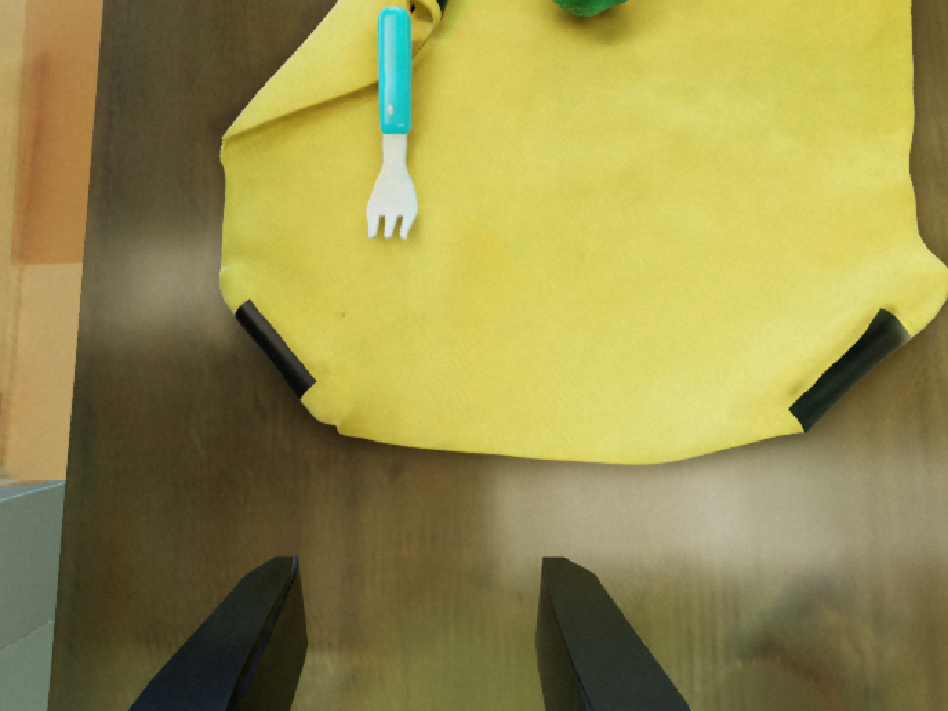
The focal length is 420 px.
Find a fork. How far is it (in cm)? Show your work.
Pixel: (396, 177)
Endpoints: (391, 7), (391, 233)
Span in pixels = 233 − 7 = 226 px
Physical span ≈ 9.2 cm
Distance = focal length × physical span ÷ span in pixels = 420 × 9.2 ÷ 226 = 17.1 cm
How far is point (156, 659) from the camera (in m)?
0.183
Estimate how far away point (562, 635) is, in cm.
7.3
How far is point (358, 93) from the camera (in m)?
0.196
